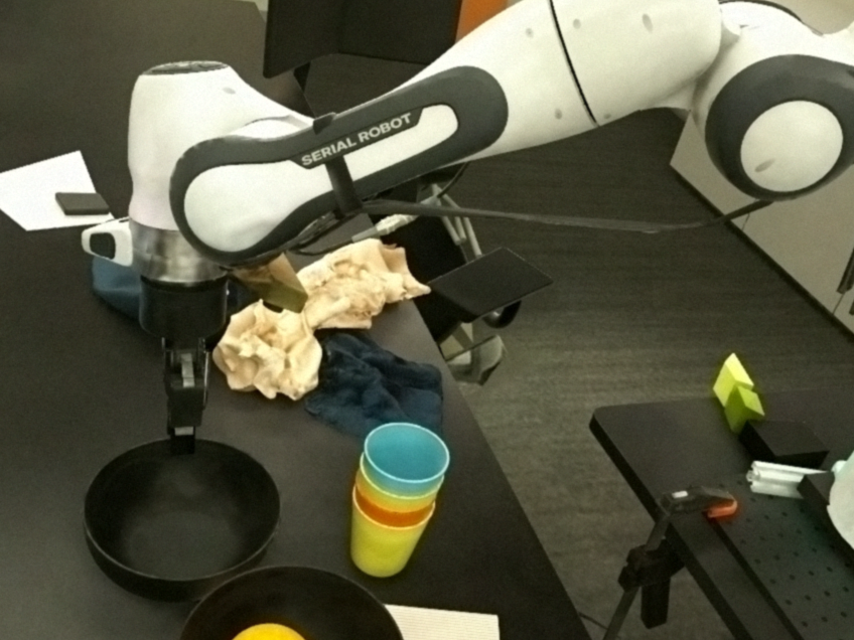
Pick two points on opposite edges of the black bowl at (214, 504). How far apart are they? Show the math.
Real size ≈ 17.2 cm
Edges: (96, 563), (263, 466)
Size in pixels = √((263 − 96)² + (563 − 466)²) = 193 px
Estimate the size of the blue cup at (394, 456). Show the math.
Real size ≈ 7.6 cm
Edges: (363, 449), (446, 469)
Size in pixels = √((446 − 363)² + (469 − 449)²) = 85 px
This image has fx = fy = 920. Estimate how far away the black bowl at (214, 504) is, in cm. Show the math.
Depth = focal length × real size ÷ size in pixels = 920 × 17.2 ÷ 193 = 82.0 cm
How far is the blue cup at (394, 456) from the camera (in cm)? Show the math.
Depth = focal length × real size ÷ size in pixels = 920 × 7.6 ÷ 85 = 82.3 cm
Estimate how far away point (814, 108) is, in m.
0.613
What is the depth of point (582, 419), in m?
2.364
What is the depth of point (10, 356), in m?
1.011
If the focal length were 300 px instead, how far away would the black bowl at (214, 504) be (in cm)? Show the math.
Depth = focal length × real size ÷ size in pixels = 300 × 17.2 ÷ 193 = 26.7 cm
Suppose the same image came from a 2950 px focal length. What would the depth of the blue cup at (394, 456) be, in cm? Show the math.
Depth = focal length × real size ÷ size in pixels = 2950 × 7.6 ÷ 85 = 263.8 cm
